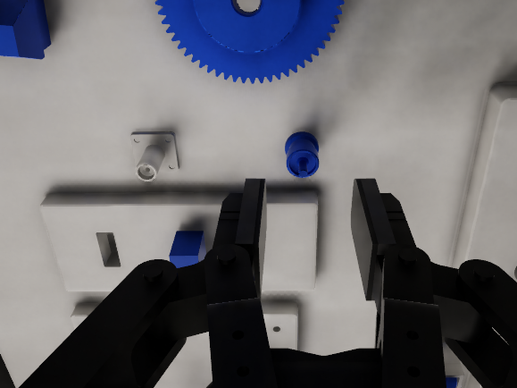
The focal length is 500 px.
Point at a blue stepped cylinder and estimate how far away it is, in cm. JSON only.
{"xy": [300, 157], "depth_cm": 19.2}
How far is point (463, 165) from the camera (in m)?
0.210
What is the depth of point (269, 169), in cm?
21.1
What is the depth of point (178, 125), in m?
0.200
